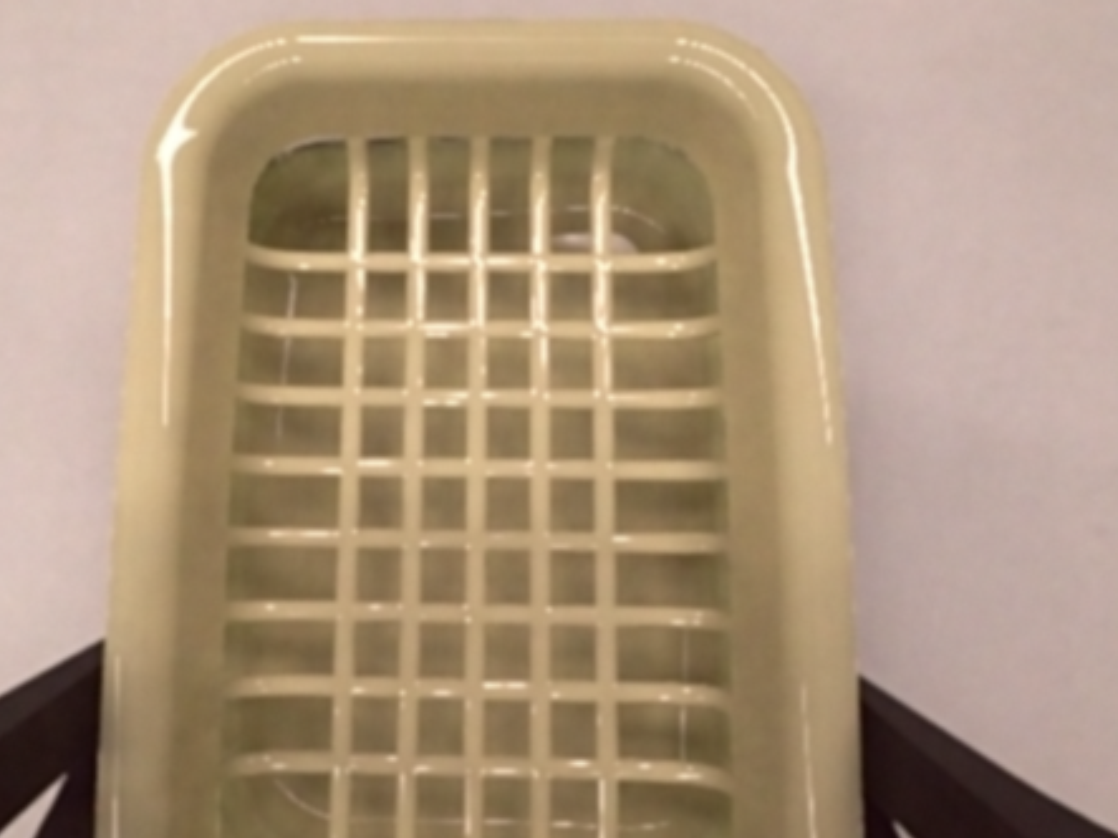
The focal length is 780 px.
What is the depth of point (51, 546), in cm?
14.7
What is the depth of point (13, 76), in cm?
15.9
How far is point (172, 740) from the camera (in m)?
0.090
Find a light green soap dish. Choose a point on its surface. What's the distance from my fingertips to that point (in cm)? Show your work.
Where the fingertips would meet: at (476, 671), depth ~ 10.8 cm
Light green soap dish: at (596, 74), depth ~ 9.8 cm
Forward = object depth - fingertip depth = 9.8 - 10.8 = -1.0 cm
Right of the fingertips ~ 1.5 cm
Down from the fingertips ~ -7.9 cm
Straight-line distance = sqrt(forward**2 + right**2 + down**2) = sqrt((-1.0)**2 + 1.5**2 + (-7.9)**2) = 8.1 cm
